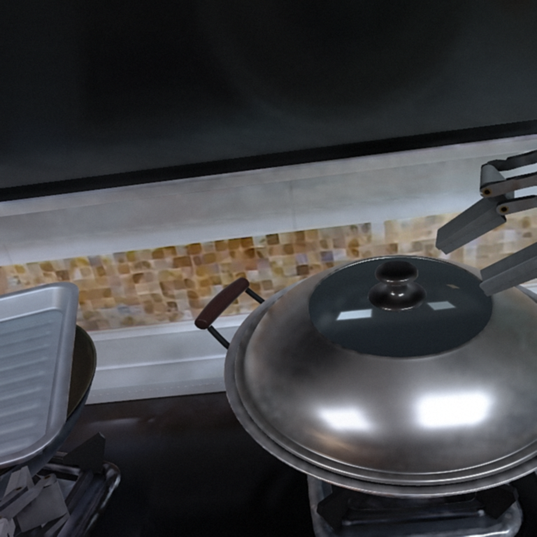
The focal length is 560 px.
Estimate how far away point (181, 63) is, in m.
0.54
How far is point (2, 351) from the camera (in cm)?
74.1
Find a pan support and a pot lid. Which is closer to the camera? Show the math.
Pan support: pixel (338, 516), depth ~ 62.7 cm
Pot lid: pixel (377, 354), depth ~ 53.1 cm
Compare the depths: 53.1 < 62.7
Closer to the camera: pot lid
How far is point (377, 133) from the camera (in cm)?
69.3
